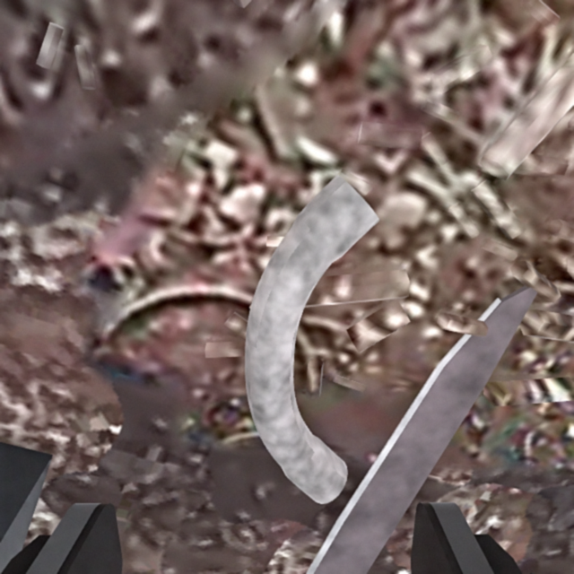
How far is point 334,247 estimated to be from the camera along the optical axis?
13.8cm

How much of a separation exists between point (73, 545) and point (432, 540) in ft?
0.209

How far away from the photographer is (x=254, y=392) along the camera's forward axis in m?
0.159

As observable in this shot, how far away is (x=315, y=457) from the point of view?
174mm

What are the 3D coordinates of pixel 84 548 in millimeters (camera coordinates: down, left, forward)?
(46, 35, 70)

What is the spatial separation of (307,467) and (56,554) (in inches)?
4.72

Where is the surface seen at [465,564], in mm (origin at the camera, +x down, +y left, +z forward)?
(46, -29, 66)

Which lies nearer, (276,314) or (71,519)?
(71,519)

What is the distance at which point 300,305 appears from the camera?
14.8cm

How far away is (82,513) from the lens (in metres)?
0.076

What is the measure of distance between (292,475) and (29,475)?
110 millimetres

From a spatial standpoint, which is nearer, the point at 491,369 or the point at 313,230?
the point at 313,230

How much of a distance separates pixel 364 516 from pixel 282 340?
0.116 m

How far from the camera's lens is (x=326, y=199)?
136mm

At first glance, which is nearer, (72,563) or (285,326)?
(72,563)

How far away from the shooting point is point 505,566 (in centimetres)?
7.0

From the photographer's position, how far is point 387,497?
0.651 feet
